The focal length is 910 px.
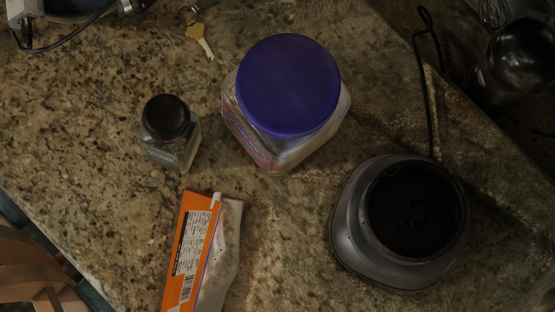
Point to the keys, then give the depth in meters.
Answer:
(198, 29), 1.157 meters

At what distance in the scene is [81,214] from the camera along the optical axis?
1.107 m

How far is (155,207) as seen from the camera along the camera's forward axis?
3.653 ft

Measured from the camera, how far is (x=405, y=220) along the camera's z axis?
3.407ft

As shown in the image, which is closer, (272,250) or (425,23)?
(272,250)

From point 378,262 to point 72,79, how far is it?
1.458 ft

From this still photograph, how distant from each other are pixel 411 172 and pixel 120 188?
0.354 meters

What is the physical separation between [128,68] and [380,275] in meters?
0.407

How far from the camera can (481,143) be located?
45.33 inches

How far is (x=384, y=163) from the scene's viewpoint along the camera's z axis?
105.7 centimetres

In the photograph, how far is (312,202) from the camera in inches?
44.29

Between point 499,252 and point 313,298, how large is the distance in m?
0.238

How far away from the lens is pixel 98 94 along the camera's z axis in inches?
44.79

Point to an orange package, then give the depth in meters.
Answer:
(210, 240), 1.058 meters

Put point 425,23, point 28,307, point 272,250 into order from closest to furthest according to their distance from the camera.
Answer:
point 272,250 < point 425,23 < point 28,307

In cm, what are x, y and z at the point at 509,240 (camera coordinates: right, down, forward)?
(28.9, 10.5, 112.9)

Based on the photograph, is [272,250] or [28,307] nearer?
[272,250]

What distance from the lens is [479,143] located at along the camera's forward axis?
3.777 ft

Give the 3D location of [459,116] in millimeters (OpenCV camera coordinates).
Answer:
(232, -50, 1157)
